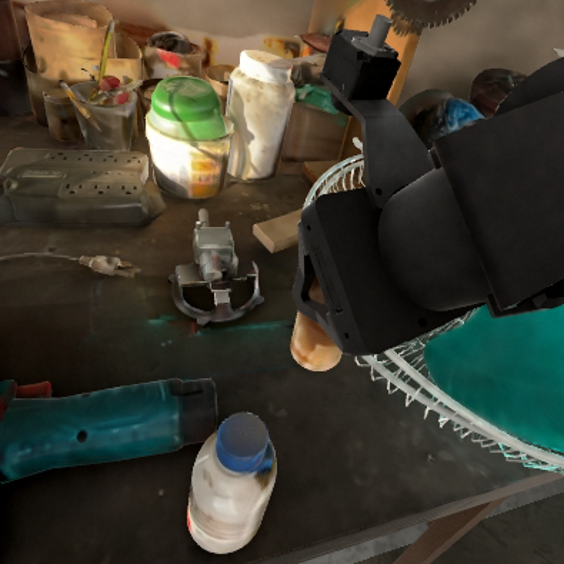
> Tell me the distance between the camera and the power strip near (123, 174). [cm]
approx. 51.8 cm
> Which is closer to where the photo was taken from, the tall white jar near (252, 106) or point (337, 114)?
the tall white jar near (252, 106)
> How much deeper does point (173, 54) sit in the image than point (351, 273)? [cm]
approx. 48.5 cm
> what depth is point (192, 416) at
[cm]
approx. 30.3 cm
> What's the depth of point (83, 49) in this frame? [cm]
approx. 57.7 cm
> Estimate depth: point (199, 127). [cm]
approx. 49.5 cm
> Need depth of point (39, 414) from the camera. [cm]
approx. 29.0 cm
